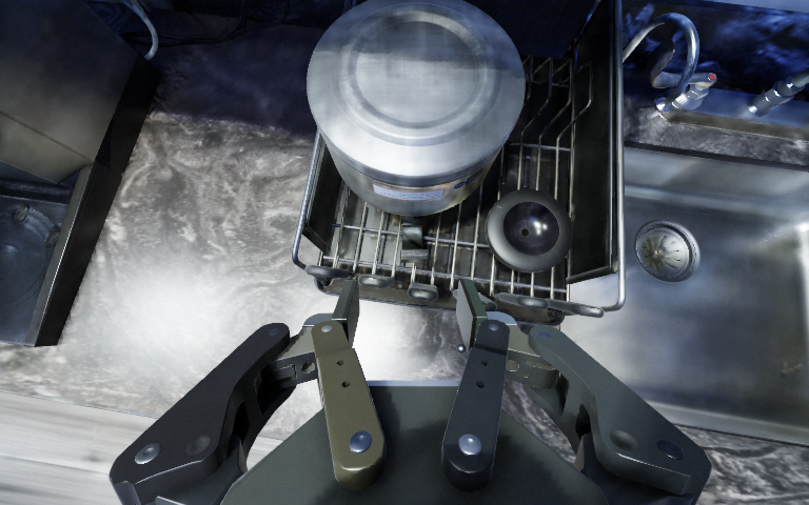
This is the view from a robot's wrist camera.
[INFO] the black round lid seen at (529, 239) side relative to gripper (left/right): Right
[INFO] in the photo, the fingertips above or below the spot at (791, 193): Below
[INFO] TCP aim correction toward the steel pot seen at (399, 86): 0.2 inches to the left, 4.3 inches up
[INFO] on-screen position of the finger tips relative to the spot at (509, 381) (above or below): Above
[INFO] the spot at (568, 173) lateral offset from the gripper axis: 8.4 inches to the right
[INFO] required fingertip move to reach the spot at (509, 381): 5.2 inches to the right, 8.6 inches down, 6.2 inches forward
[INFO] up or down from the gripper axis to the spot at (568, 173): Up
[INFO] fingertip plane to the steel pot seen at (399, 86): 4.2 inches
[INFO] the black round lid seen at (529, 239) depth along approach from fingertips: 6.9 inches
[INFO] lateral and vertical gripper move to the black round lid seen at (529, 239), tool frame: 5.3 inches to the right, 1.3 inches down
